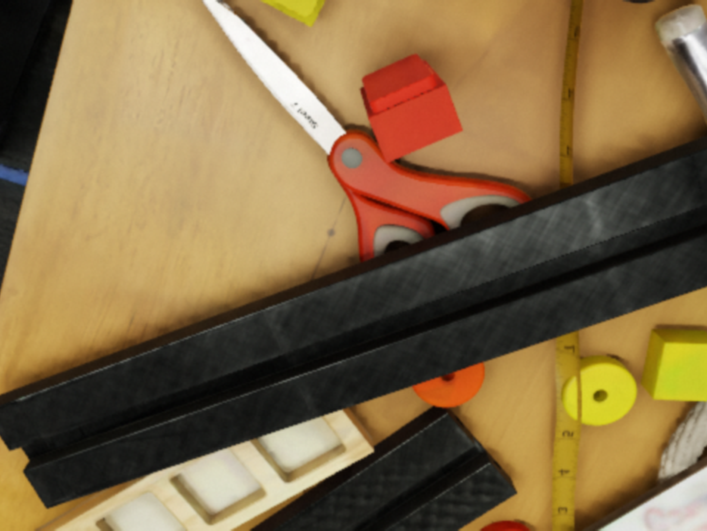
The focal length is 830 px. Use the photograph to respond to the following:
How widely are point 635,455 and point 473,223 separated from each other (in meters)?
0.171

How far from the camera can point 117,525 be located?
45.7 cm

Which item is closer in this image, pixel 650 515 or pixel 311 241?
pixel 311 241

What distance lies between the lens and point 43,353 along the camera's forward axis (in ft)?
1.377

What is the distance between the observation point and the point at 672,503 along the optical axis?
17.36 inches

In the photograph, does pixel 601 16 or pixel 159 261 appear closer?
pixel 601 16

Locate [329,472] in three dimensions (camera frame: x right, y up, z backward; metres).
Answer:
(-0.013, -0.109, -0.438)

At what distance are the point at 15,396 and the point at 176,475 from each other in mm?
96

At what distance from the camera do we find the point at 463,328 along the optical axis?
38.9 cm

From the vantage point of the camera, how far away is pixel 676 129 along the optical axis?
388mm

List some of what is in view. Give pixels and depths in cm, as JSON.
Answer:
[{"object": "tape measure", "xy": [561, 521], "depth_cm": 46.3}, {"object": "long black track", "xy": [367, 337], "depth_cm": 40.0}, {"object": "orange handled scissors", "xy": [411, 195], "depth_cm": 38.2}, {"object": "red block", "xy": [421, 98], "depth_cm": 31.4}, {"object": "yellow disc", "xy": [601, 407], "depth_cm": 43.0}]

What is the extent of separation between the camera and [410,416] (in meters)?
0.441

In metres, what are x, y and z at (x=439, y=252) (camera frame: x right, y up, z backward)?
(0.038, 0.006, -0.374)

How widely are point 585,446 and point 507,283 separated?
0.118 metres

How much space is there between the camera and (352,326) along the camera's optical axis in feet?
1.270

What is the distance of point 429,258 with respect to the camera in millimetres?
375

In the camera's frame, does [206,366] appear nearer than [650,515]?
Yes

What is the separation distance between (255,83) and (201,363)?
133 mm
